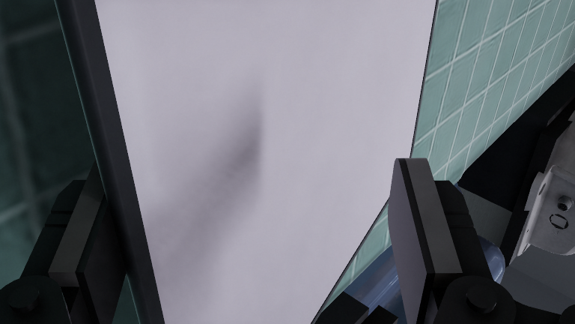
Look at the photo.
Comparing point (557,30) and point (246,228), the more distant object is point (557,30).
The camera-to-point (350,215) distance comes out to 0.286 metres.
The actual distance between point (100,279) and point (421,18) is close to 0.215 metres.
